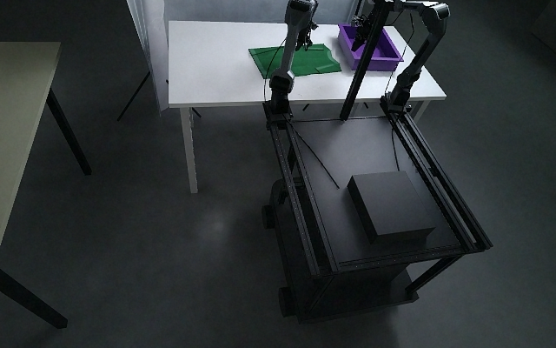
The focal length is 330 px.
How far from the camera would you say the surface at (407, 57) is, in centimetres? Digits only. 193
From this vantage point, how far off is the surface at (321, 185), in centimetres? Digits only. 130
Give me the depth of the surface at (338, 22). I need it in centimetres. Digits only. 235
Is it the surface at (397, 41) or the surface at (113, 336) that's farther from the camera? surface at (397, 41)
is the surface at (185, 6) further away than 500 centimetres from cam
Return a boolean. False
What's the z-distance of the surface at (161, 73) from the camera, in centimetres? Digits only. 222
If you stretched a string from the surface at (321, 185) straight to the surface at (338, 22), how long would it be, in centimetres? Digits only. 156
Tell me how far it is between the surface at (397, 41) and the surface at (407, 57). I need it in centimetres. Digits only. 18
